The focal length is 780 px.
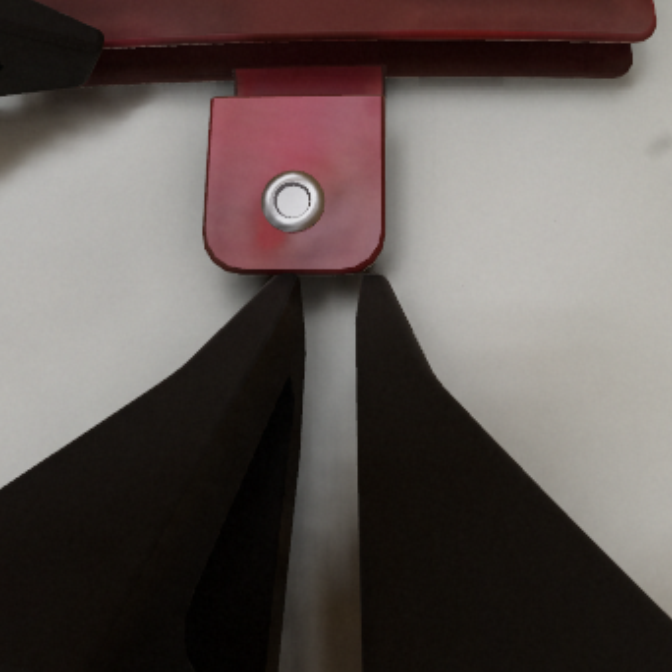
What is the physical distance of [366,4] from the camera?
4.29 inches

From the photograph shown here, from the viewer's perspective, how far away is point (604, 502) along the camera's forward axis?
0.367ft

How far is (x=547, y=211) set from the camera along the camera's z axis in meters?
0.12

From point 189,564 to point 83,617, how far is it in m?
0.02

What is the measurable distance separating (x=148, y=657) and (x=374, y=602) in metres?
0.02

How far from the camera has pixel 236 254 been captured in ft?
0.34

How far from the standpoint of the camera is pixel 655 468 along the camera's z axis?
112mm

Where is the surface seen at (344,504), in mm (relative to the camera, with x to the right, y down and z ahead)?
(1, 25, 115)

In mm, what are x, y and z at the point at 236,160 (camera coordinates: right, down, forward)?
(-14, -24, 107)

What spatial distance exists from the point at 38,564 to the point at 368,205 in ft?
0.23

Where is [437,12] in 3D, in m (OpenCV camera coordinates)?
(0.015, -0.048, 0.108)

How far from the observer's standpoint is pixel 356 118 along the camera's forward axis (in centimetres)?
10.6

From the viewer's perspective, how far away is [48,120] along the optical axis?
0.421 ft

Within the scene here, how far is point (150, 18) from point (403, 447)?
0.08 m

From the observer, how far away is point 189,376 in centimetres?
7.5

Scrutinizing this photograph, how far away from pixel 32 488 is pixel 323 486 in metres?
0.06

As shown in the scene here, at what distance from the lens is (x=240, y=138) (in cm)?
10.7
